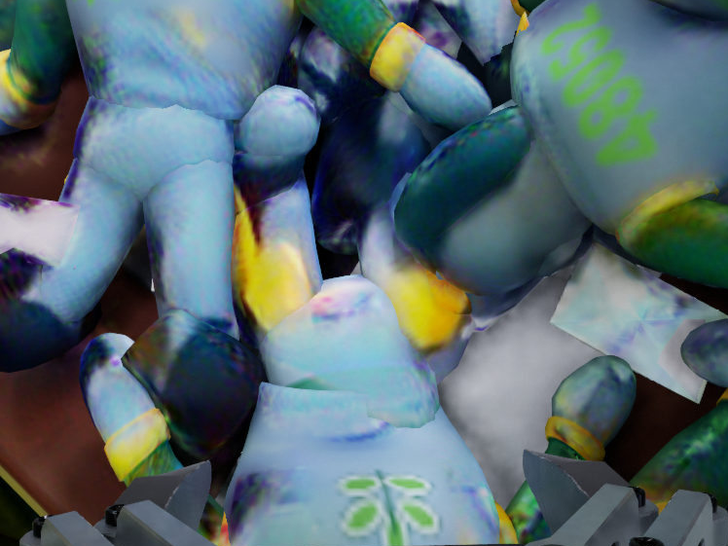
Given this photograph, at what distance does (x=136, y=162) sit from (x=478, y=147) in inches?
4.68

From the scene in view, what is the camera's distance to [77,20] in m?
0.270

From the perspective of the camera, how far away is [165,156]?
0.267 meters

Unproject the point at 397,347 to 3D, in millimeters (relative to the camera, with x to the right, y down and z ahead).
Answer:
(12, 27, 271)

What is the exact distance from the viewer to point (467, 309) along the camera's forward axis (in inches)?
11.31

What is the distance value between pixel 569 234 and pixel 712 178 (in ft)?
0.166

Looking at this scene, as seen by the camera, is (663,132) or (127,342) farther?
(127,342)

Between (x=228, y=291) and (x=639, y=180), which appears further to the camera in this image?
(x=228, y=291)

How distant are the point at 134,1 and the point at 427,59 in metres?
0.103

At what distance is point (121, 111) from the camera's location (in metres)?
0.264

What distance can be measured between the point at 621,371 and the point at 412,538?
0.115 m

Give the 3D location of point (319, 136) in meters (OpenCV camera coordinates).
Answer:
(-0.019, -0.059, 0.328)

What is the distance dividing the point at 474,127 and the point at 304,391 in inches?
4.20

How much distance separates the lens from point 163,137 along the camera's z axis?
10.43 inches

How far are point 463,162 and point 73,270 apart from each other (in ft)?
0.469

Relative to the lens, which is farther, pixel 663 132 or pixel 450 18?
pixel 450 18

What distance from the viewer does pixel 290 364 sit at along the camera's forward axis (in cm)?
26.5

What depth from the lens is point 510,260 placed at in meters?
0.270

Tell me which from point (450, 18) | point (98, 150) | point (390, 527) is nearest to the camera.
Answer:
point (390, 527)

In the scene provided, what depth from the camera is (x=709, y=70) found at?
0.221 meters

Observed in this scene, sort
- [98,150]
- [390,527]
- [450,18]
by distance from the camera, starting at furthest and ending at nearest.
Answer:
[450,18]
[98,150]
[390,527]

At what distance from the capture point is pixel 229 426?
261mm

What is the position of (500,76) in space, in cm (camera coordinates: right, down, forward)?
(5.4, -7.8, 30.0)
